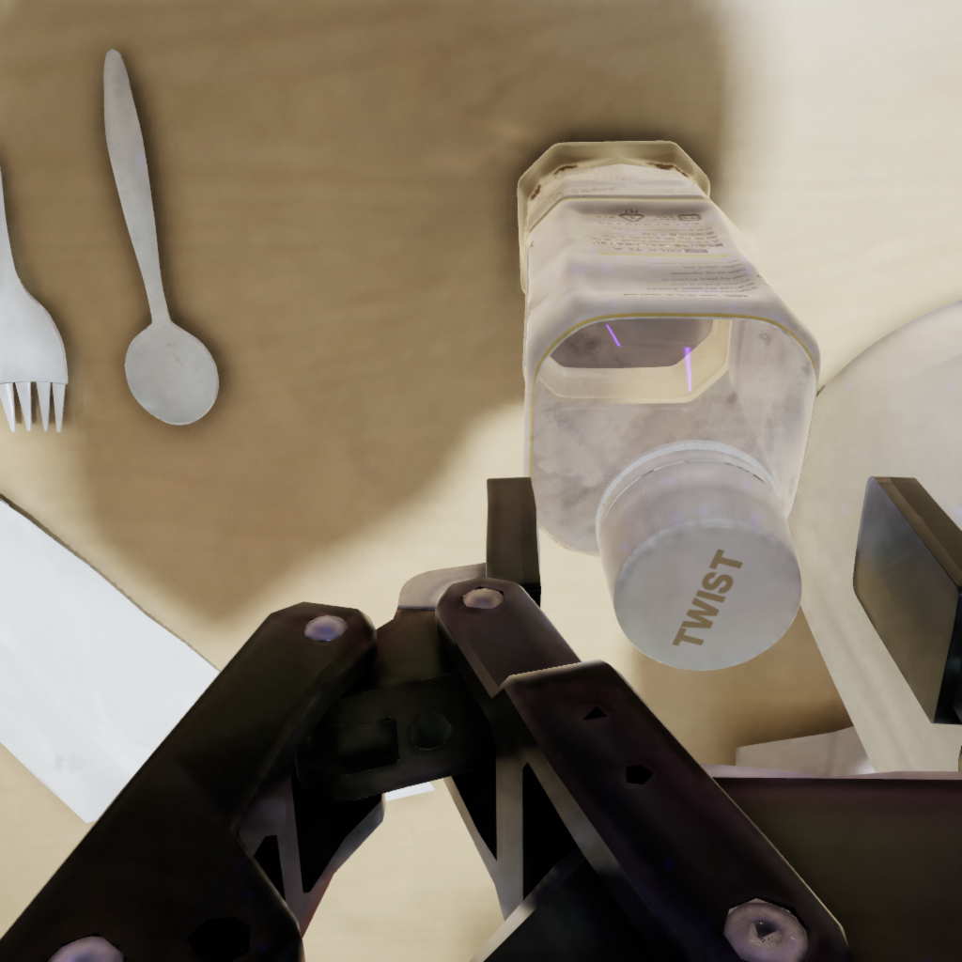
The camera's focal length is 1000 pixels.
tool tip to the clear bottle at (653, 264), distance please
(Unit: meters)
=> It's 0.071 meters.
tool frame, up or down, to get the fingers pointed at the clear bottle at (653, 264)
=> You'd move up.
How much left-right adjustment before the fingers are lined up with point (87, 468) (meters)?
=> My estimate is 0.199 meters to the left.
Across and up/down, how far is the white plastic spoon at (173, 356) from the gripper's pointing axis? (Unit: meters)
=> Go 0.155 meters to the left and 0.034 meters down.
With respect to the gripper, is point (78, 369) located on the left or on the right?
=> left
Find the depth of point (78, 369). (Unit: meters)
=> Depth: 0.381 meters.
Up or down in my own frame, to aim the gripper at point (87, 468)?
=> In gripper coordinates, pointing straight at point (87, 468) requires the gripper to move down.
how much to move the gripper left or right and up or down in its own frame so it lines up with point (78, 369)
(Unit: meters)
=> Aligning the claw with point (78, 369) in the gripper frame takes 0.194 meters to the left and 0.041 meters down.
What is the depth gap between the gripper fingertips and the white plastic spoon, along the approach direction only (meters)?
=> 0.204 meters in the pointing direction.
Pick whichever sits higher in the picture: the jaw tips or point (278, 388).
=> In the picture, point (278, 388) appears higher than the jaw tips.
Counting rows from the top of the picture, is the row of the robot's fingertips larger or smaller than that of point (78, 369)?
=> The row number is larger for the robot's fingertips.
